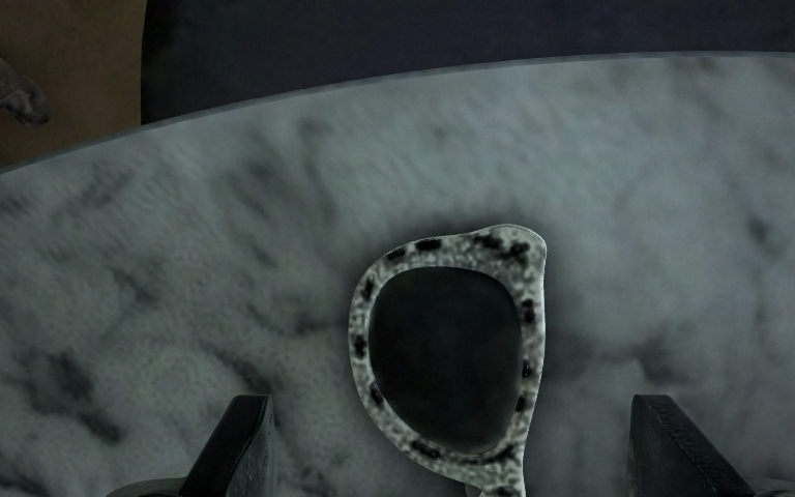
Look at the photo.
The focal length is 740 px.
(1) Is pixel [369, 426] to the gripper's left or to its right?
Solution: left
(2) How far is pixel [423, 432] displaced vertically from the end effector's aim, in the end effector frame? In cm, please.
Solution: down: 1.1
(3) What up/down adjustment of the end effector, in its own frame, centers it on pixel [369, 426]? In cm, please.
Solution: down: 1.7
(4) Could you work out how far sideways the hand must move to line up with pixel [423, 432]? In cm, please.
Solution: left: 0.3
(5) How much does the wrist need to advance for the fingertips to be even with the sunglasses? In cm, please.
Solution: 1.9
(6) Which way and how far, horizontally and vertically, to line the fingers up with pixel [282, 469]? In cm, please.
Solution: left: 3.8; down: 2.9
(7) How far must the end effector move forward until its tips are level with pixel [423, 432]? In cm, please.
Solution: 2.0
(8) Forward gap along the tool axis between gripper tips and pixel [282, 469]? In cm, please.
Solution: 3.5
